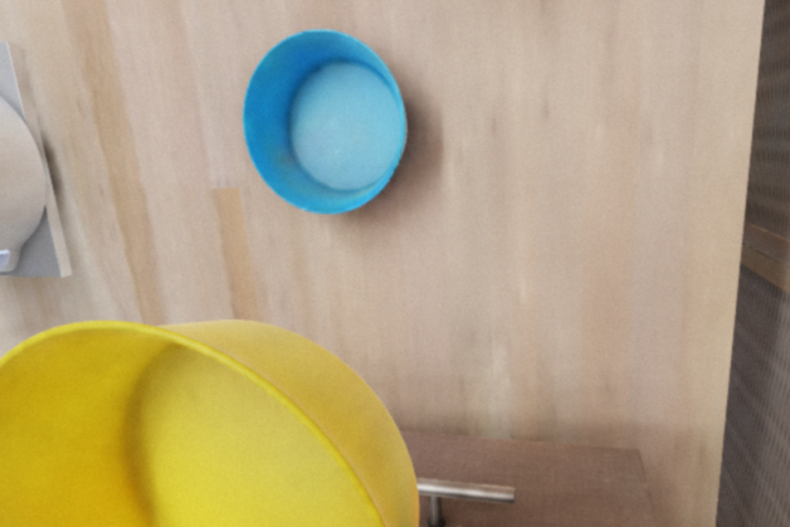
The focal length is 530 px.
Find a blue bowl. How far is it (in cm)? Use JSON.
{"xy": [317, 113], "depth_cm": 39.6}
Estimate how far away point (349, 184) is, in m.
0.405
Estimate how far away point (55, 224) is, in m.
0.484
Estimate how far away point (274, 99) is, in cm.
38.3
